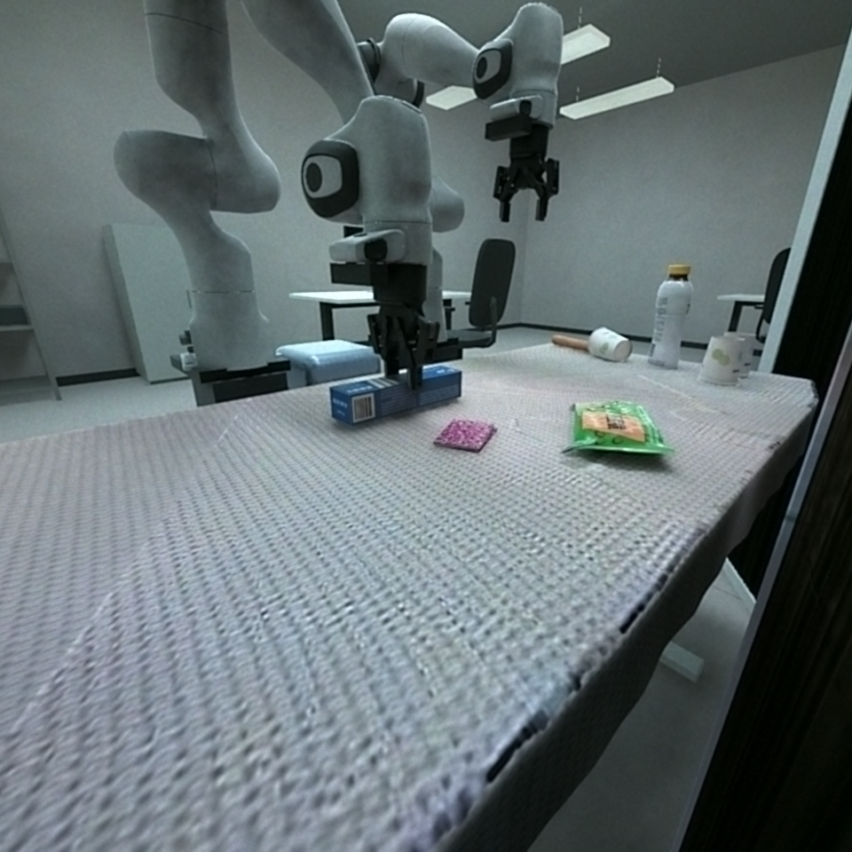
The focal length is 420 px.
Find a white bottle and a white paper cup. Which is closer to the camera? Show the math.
White bottle: pixel (665, 334), depth: about 91.5 cm
White paper cup: pixel (600, 343), depth: about 101.1 cm
Comparison: 91.5 < 101.1
Closer: white bottle
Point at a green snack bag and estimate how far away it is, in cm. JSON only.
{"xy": [634, 431], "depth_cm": 48.8}
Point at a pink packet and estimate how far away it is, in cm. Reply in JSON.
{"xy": [469, 430], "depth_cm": 53.3}
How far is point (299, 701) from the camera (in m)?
0.203
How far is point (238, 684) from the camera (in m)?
0.211
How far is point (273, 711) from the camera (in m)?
0.198
